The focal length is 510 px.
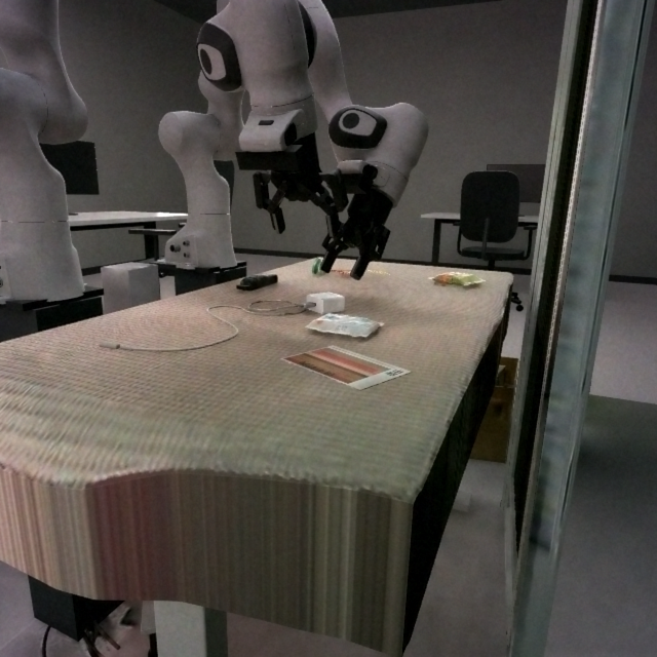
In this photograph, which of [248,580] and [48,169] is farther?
[48,169]

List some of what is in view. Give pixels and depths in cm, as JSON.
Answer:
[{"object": "white cable", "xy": [134, 348], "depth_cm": 67.2}, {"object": "green snack bag", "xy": [449, 279], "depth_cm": 120.5}, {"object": "striped card", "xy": [355, 369], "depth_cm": 62.0}, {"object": "black hair clipper", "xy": [250, 285], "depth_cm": 108.0}, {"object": "white charger block", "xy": [325, 305], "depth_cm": 89.9}]

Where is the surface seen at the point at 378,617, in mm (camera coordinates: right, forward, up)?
(39, 402, -228)

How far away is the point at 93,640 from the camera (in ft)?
3.507

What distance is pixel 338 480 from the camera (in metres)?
0.393

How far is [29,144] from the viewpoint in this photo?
0.851 meters

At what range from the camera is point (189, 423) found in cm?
47.1

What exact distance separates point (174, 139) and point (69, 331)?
25.67 inches

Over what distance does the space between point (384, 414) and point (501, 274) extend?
101.9 cm

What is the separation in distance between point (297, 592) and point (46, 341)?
1.649 feet

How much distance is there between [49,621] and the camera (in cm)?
110.6

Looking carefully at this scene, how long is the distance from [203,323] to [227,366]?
0.710 ft

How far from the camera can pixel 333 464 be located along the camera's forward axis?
1.337 feet

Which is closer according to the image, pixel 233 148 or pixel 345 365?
pixel 345 365

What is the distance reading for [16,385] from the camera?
1.826 ft

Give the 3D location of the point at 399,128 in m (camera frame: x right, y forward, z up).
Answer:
(0.128, 0.916, 0.358)

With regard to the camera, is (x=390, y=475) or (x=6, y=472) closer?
(x=390, y=475)

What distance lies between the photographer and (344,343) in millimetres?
729
